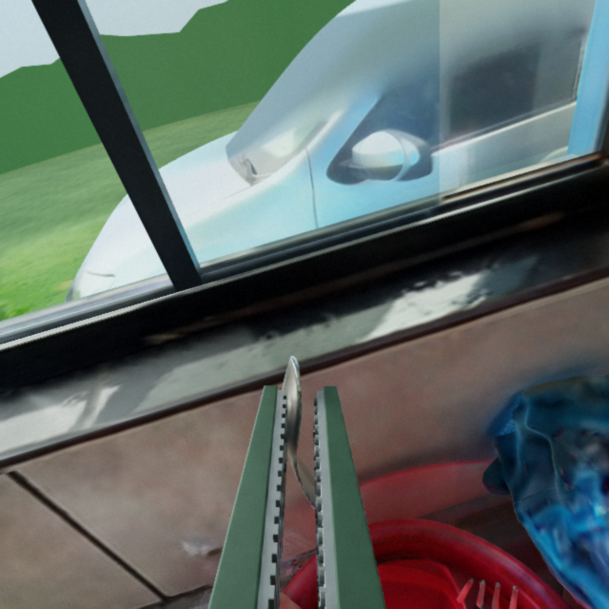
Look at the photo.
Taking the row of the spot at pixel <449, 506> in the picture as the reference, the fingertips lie above it.
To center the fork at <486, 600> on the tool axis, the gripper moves 3.8 in to the right and 5.4 in down.
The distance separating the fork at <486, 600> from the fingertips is 6.6 in.
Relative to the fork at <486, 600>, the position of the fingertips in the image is higher.
